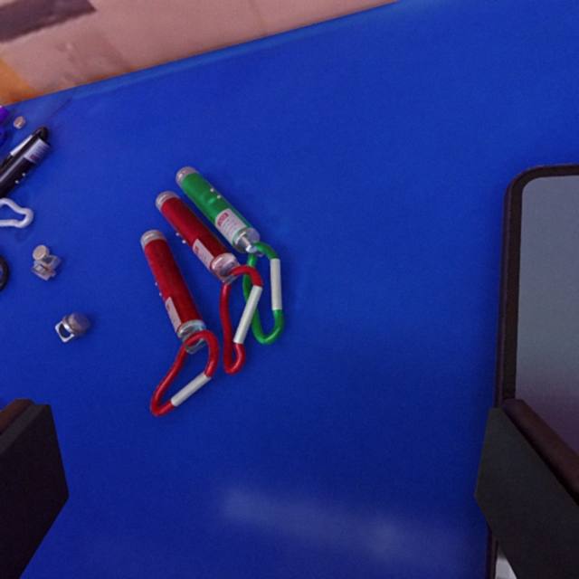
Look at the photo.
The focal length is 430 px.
Report the distance the black laser pointer seen at [14, 166] lies ahead of the fingertips along the gripper's heading. Give it in m. Answer: Approximately 0.242m.
I'm trying to aim at the red cylinder seen at [217, 252] — tell me the sideways and up/down shift. Give it in m. Answer: Left: 0.028m / up: 0.008m.
By how much, and which way, is point [175, 46] off to the side of the gripper, in m? Answer: Left: 0.071m.
Exercise: find the lateral displacement from the fingertips to the end cap seen at [45, 269]. Give it in m. Answer: Left: 0.135m.
Estimate the left/right move needed to align the gripper with the white carabiner seen at [21, 211]. Give it in m. Answer: Left: 0.173m.
Is the tool tip left of the black laser pointer seen at [14, 166]? Answer: No.
Verify: TCP axis passes within 0.01m of point [254, 326]. Answer: No.
